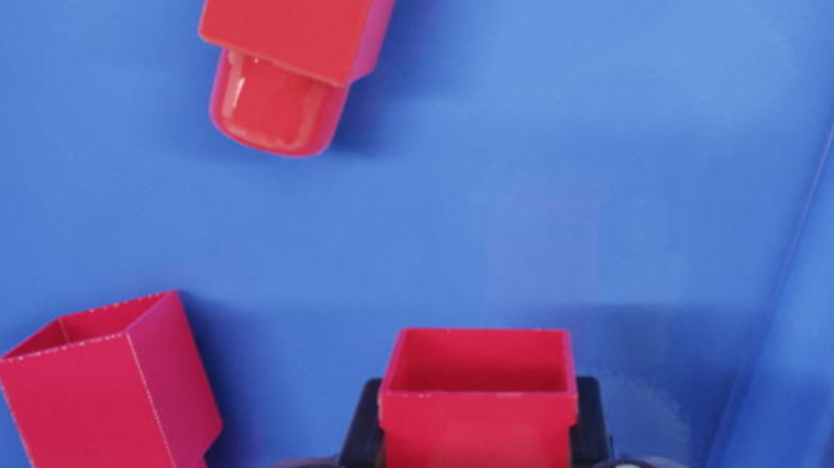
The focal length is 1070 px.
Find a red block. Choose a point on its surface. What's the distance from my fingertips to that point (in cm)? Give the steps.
Where the fingertips would meet: pixel (485, 429), depth ≈ 19.6 cm
Red block: pixel (142, 405), depth ≈ 23.1 cm
Ahead = object depth - fingertip depth = 23.1 - 19.6 = 3.5 cm
Right of the fingertips ≈ -7.6 cm
Down from the fingertips ≈ 0.1 cm
Total distance = sqrt(ahead^2 + right^2 + down^2) = sqrt(3.5^2 + (-7.6)^2 + 0.1^2) = 8.4 cm
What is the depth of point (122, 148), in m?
0.251
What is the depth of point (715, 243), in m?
0.252
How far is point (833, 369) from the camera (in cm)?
23.1
